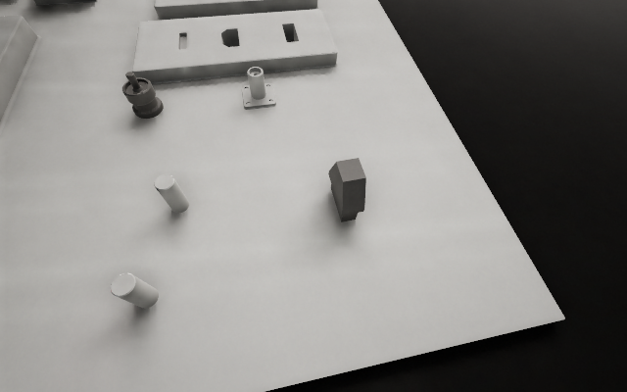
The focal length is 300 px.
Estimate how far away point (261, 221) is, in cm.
13.0
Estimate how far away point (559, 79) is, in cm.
19.8
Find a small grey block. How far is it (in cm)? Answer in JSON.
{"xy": [350, 178], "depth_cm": 11.2}
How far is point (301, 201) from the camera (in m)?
0.136
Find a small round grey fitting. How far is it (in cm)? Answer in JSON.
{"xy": [145, 102], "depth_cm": 15.0}
